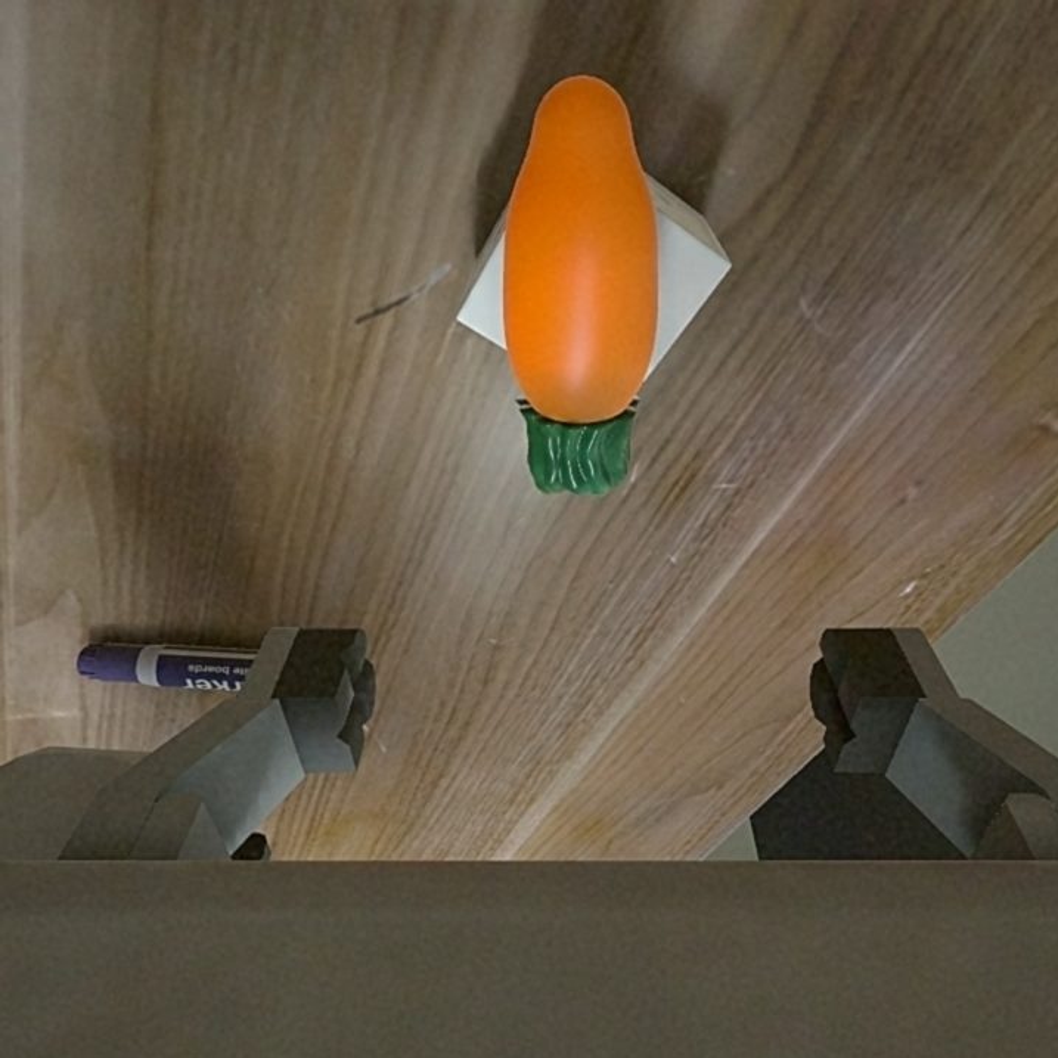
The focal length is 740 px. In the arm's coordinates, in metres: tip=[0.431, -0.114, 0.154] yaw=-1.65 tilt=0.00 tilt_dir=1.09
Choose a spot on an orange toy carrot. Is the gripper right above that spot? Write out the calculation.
Orange toy carrot: at (595, 173)
Going straight down, the gripper lands at: (585, 442)
Offset right in the image ≈ 0.000 m
Offset up in the image ≈ 0.060 m
Image right, in the arm's axes = (cos(yaw), sin(yaw)) = (cos(-1.65), sin(-1.65)) = (-0.079, -0.997)
Image up, in the arm's axes = (-sin(yaw), cos(yaw)) = (0.997, -0.079)
Move = offset right * image right + offset up * image up = 0.000 * (-0.079, -0.997) + 0.060 * (0.997, -0.079) = (0.060, -0.005) m
Goal = tip + move = (0.431, -0.114) + (0.060, -0.005) = (0.491, -0.119) m
Length of the move = sqrt(0.060^2 + (-0.005)^2) = 0.060 m
Lined up (within 0.02 m)? 0.060 >= 0.02, so no
